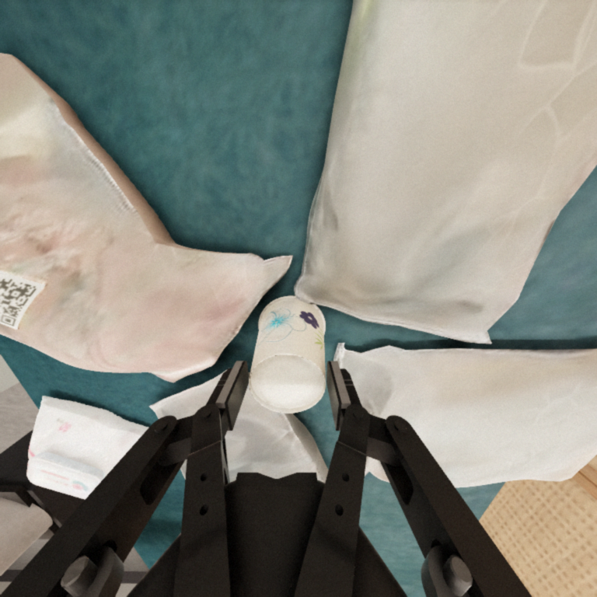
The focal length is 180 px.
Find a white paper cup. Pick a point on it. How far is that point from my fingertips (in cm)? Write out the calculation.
Where the fingertips would meet: pixel (287, 373), depth ≈ 13.5 cm
White paper cup: pixel (283, 361), depth ≈ 12.0 cm
Ahead = object depth − fingertip depth = 12.0 − 13.5 = -1.5 cm
Right of the fingertips ≈ -0.2 cm
Down from the fingertips ≈ -1.3 cm
Total distance = √(ahead² + right² + down²) = √((-1.5)² + (-0.2)² + (-1.3)²) = 2.0 cm
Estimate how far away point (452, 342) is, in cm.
20.4
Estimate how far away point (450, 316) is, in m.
0.17
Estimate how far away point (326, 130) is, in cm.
13.8
